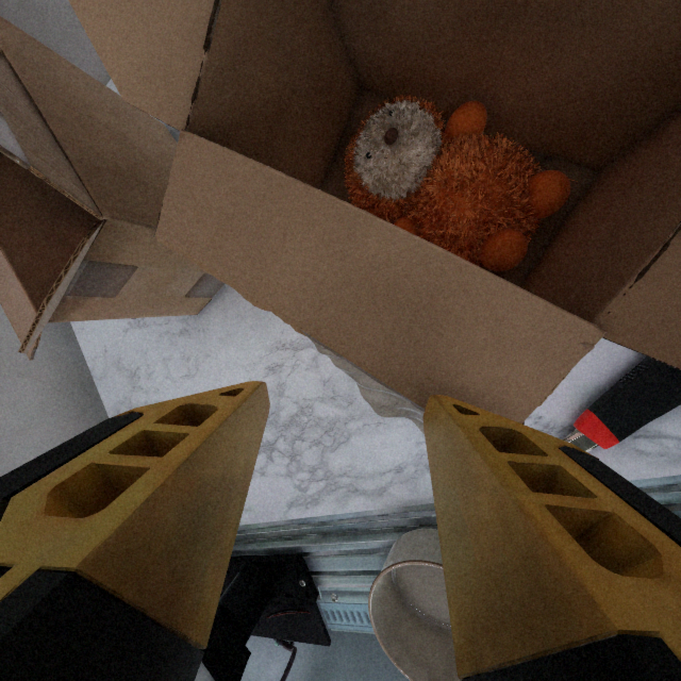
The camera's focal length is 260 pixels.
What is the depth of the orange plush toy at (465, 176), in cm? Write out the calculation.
Real size ≈ 15.6 cm
Edge pixels: (359, 125), (546, 216)
Size in the image = √((546 − 359)² + (216 − 125)²) = 208 px
Depth = focal length × real size / size in the image = 260 × 15.6 / 208 = 19.5 cm
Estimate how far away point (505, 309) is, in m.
0.104
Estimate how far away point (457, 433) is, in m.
0.066
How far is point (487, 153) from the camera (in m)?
0.176
